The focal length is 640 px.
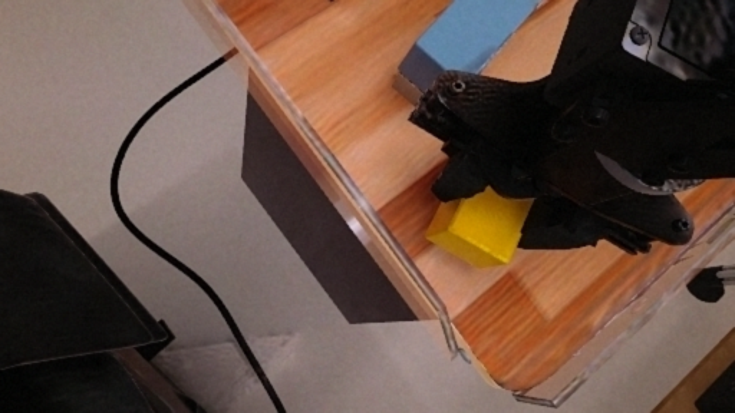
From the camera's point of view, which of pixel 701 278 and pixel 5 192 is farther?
pixel 701 278

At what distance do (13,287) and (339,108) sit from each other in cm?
15.3

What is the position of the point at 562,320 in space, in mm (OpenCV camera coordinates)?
(92, 54, 301)

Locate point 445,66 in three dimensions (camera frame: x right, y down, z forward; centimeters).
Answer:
(3.2, -5.8, 26.3)

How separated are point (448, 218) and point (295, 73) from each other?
103mm

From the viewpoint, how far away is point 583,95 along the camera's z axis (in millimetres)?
143

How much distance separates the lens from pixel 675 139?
0.439ft

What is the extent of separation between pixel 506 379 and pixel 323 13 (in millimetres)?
191

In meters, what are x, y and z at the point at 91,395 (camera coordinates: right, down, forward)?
(-0.103, 0.071, 0.239)

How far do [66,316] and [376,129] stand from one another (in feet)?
0.501

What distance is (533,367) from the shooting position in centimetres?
29.3

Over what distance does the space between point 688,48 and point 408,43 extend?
7.64 inches

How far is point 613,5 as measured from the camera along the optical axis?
0.454 ft

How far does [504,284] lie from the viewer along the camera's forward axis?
29.8 centimetres

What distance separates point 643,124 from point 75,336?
196 millimetres

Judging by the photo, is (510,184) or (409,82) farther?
(409,82)

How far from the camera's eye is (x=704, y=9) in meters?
0.131

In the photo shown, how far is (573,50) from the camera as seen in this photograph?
14.9cm

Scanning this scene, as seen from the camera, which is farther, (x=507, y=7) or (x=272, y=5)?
(x=272, y=5)

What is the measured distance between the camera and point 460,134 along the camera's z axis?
222mm

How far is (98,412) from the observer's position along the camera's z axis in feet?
0.781

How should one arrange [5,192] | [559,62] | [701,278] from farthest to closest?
[701,278]
[5,192]
[559,62]

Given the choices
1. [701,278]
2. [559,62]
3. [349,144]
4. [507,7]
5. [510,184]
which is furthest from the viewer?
[701,278]
